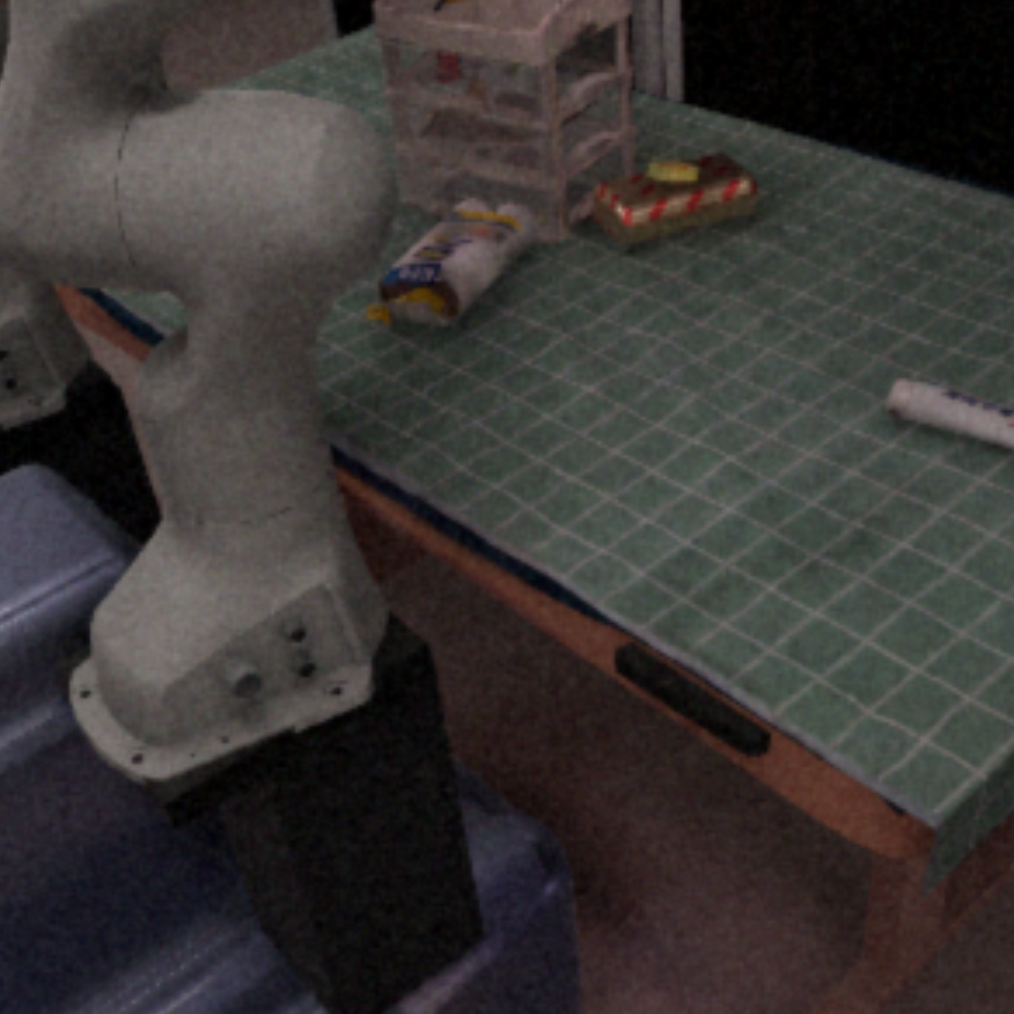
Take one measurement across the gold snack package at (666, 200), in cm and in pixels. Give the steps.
Real size ≈ 16.5 cm
Edges: (594, 218), (756, 178)
Apparent size = √((756 - 594)² + (218 - 178)²) = 167 px
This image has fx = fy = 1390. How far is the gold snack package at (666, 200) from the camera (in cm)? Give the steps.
Depth = focal length × real size / apparent size = 1390 × 16.5 / 167 = 137.3 cm
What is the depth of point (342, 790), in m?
0.972
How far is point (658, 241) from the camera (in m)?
1.398
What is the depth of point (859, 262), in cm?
131.5
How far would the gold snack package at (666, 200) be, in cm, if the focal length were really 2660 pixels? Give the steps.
Depth = focal length × real size / apparent size = 2660 × 16.5 / 167 = 262.8 cm
